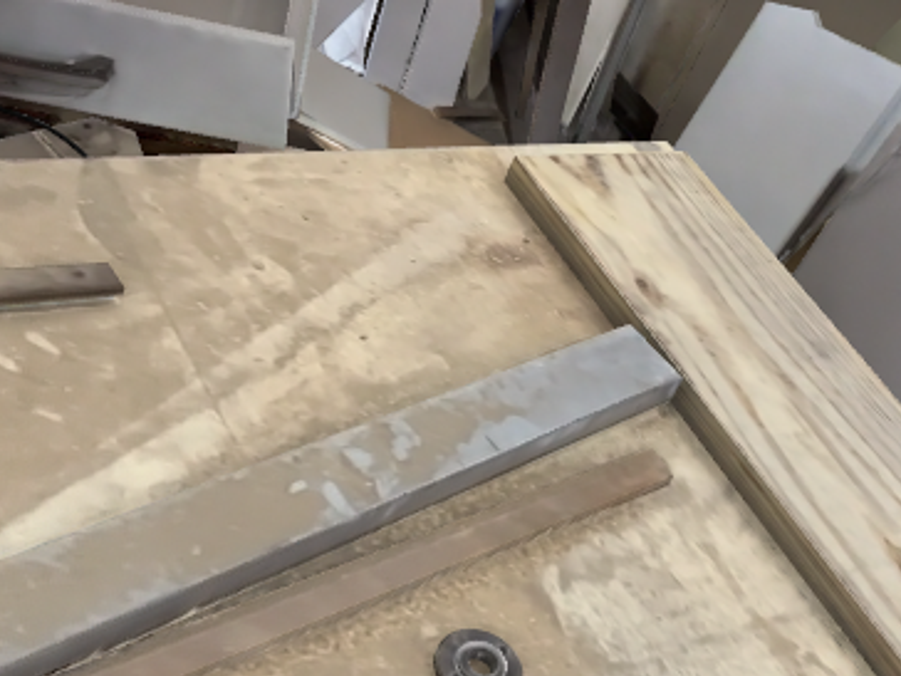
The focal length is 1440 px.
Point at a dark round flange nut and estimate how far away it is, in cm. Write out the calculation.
Pixel: (449, 654)
Endpoints: (433, 669), (522, 669)
Span in the image = 522 − 433 = 89 px
Physical span ≈ 4.1 cm
Distance from the camera = focal length × physical span ÷ span in the image = 1440 × 4.1 ÷ 89 = 66.3 cm
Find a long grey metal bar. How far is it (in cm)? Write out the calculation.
Pixel: (303, 508)
Endpoints: (204, 483), (251, 588)
Span in the image = √((251 − 204)² + (588 − 483)²) = 115 px
Physical span ≈ 5.1 cm
Distance from the camera = focal length × physical span ÷ span in the image = 1440 × 5.1 ÷ 115 = 63.9 cm
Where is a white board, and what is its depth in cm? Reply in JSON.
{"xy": [803, 78], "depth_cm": 231.2}
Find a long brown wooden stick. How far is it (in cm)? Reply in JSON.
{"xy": [300, 612], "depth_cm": 61.2}
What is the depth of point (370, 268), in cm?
80.2
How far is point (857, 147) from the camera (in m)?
2.252
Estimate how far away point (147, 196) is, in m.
0.770
